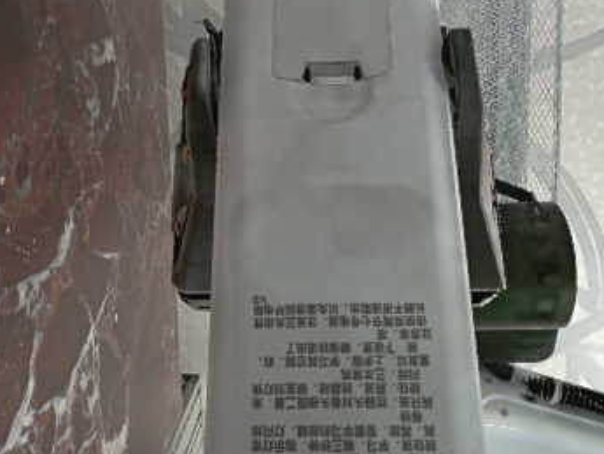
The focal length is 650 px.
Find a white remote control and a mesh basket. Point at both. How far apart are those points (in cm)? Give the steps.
White remote control: pixel (305, 239), depth ≈ 12.2 cm
Mesh basket: pixel (561, 25), depth ≈ 57.6 cm
Difference in the image plane ≈ 28.4 cm
Depth difference = 57.6 - 12.2 = 45.4 cm
Straight-line distance = √(difference in the image plane² + depth difference²) = √(28.4² + 45.4²) = 53.6 cm
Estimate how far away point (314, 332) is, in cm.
11.4
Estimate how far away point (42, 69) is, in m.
0.37
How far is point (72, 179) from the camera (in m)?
0.41
